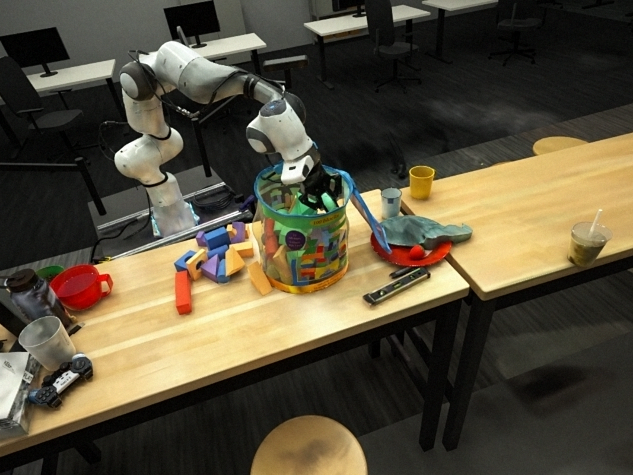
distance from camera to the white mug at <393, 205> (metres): 1.45
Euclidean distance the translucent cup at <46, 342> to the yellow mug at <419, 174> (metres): 1.31
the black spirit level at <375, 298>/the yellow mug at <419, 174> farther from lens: yellow mug
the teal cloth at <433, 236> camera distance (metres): 1.33
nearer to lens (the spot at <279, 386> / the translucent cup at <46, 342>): translucent cup at <46, 342>
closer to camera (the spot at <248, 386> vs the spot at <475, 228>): spot at <475, 228>
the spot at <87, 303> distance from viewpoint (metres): 1.26
